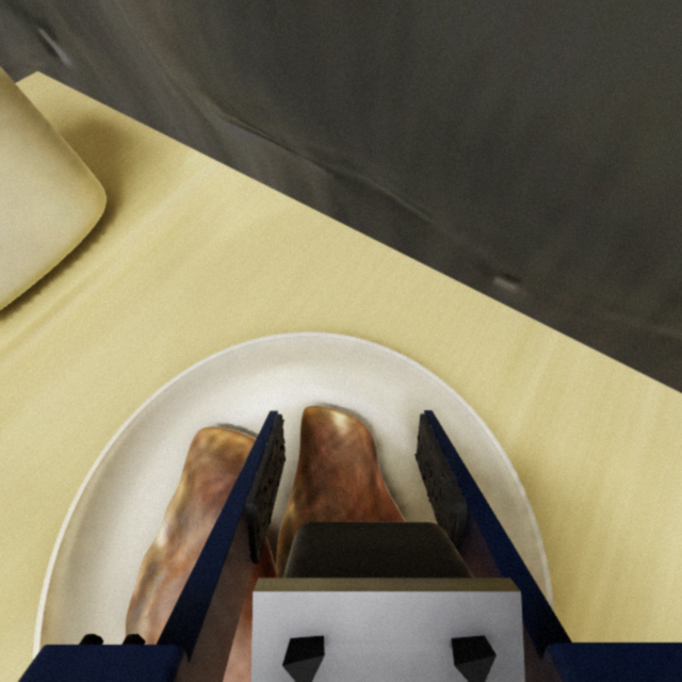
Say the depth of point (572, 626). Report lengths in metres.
Looks like 0.150 metres.
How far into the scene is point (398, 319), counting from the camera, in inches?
It's about 8.6 inches away.
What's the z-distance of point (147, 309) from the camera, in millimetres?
It's roughly 222 millimetres from the lens.
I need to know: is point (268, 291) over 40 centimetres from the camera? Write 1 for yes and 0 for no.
0
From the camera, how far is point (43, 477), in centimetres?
Approximately 17.8 centimetres.
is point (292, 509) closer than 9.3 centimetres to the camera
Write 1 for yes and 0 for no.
0
